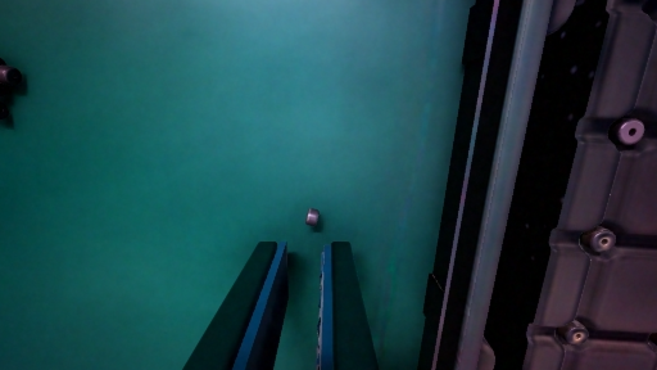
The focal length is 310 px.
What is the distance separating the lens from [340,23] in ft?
0.303

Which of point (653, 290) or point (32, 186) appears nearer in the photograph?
point (653, 290)

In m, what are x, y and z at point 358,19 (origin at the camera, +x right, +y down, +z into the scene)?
(0.009, -0.049, 0.092)

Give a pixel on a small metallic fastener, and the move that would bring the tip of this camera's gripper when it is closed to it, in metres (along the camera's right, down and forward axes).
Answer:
[601, 243], offset (0.069, -0.014, -0.029)

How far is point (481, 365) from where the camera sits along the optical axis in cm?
8.0

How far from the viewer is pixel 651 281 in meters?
0.072

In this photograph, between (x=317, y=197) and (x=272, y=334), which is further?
(x=317, y=197)

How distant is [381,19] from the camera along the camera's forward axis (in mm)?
92

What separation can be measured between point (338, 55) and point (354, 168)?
1.38 inches

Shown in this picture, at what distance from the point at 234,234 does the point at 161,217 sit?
0.025 m

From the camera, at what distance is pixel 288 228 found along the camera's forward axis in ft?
0.351

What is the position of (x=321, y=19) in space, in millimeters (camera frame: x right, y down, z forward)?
(-2, -49, 92)

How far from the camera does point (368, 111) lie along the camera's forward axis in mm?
98

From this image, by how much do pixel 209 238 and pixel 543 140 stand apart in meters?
0.103

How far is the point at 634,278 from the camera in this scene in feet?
0.236

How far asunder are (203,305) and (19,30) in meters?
0.103

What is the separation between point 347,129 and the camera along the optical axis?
0.099 m
